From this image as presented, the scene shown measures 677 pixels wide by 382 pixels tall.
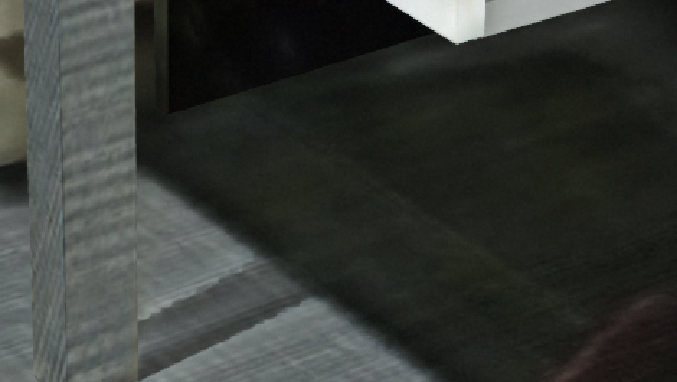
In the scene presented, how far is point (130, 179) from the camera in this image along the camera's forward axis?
2.148 metres

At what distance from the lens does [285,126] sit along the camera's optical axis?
2566mm

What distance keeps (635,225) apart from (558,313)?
0.147 m

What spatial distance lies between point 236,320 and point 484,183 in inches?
11.02

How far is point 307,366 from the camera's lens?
224.7 centimetres

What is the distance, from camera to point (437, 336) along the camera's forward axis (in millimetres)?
2286

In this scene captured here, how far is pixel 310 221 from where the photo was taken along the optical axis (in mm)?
2430

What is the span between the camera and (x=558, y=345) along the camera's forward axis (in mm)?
2279

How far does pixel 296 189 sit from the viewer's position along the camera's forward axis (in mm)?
2473

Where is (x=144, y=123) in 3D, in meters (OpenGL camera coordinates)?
(-0.153, 0.053, -2.565)

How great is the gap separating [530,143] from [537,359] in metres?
0.326

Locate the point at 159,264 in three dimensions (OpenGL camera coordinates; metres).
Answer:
(-0.131, -0.054, -2.368)

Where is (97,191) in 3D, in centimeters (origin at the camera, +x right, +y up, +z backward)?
(-15.9, 0.0, -213.5)

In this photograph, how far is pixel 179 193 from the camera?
8.083 feet

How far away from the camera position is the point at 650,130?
101.23 inches
